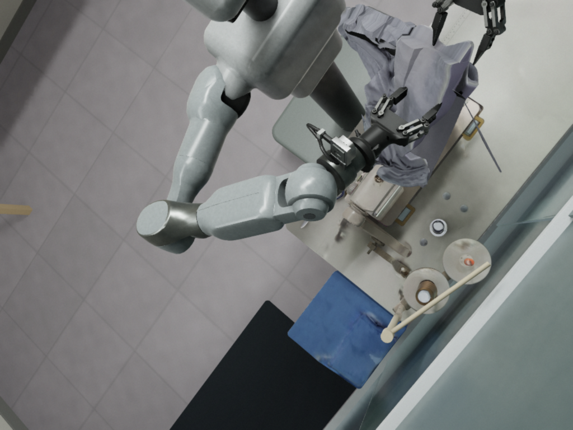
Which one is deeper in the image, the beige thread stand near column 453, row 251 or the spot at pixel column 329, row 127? the spot at pixel column 329, row 127
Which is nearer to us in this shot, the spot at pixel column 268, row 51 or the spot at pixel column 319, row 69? the spot at pixel column 268, row 51
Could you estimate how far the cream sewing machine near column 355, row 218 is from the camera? roughly 1.4 m
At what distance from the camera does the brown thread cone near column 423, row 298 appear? roughly 1.2 m
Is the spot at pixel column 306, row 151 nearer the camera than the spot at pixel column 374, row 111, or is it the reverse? the spot at pixel column 374, row 111
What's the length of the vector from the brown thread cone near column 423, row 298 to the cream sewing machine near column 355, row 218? roughly 0.3 m
